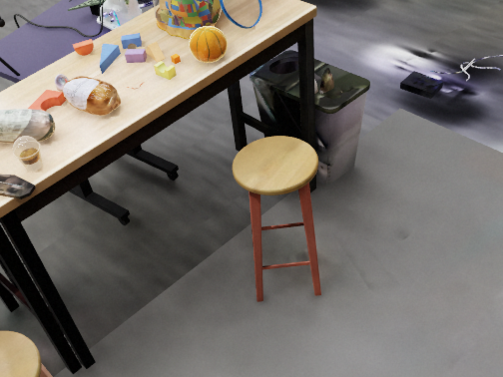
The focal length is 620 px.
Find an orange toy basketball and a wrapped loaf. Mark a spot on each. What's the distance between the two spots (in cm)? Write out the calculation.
Orange toy basketball: at (205, 48), depth ≈ 225.5 cm
Wrapped loaf: at (41, 123), depth ≈ 206.9 cm
Gap in the image plane ≈ 63.1 cm
Depth gap = 225.5 - 206.9 = 18.6 cm
Distance = sqrt(gap in the image plane^2 + depth gap^2) = sqrt(63.1^2 + 18.6^2) = 65.8 cm
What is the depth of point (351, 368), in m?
2.528
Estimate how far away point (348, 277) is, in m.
2.839
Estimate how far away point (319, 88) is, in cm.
296.5
